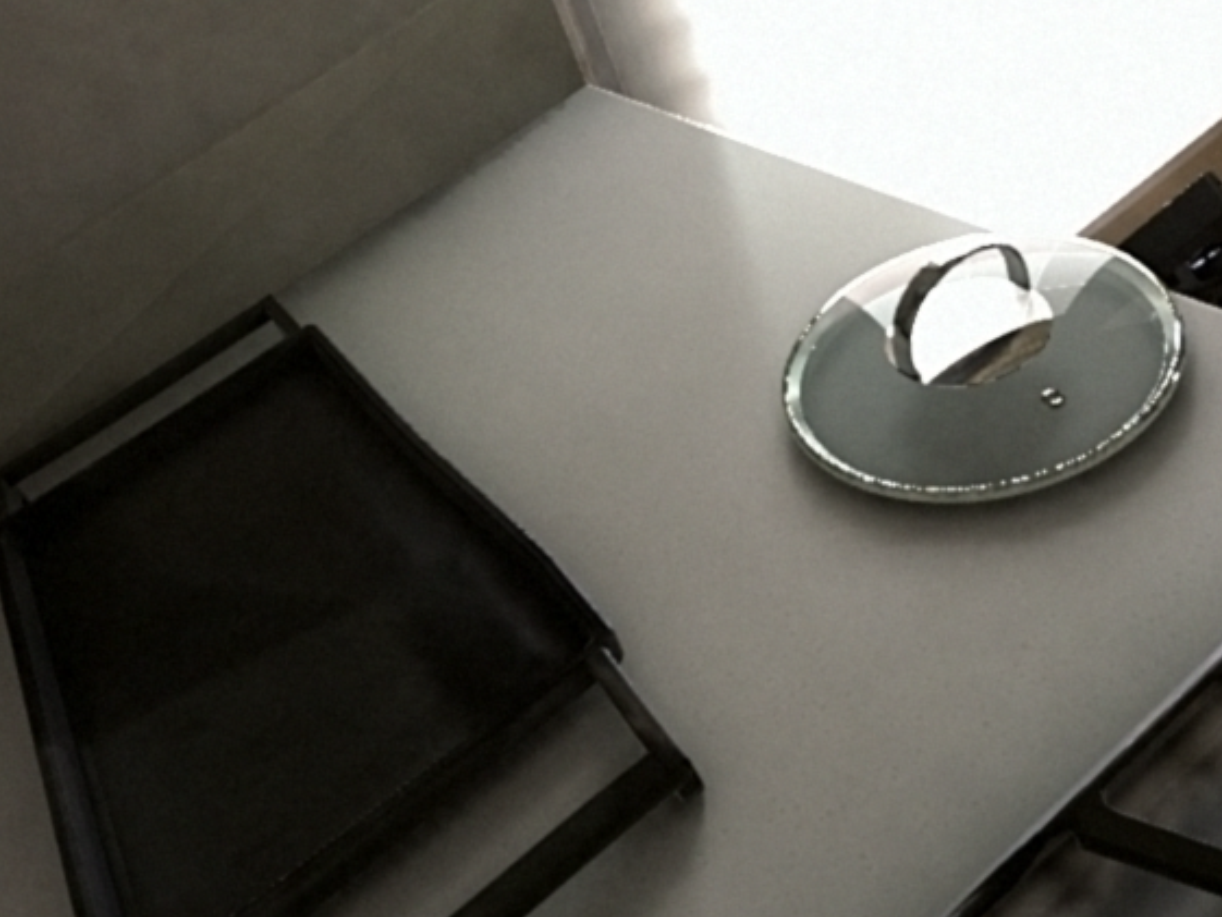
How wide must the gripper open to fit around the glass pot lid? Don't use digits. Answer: One hundred twelve millimetres.
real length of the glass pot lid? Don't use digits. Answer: One hundred seventy-two millimetres.
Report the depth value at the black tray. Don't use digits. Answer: Five hundred ninety-eight millimetres.
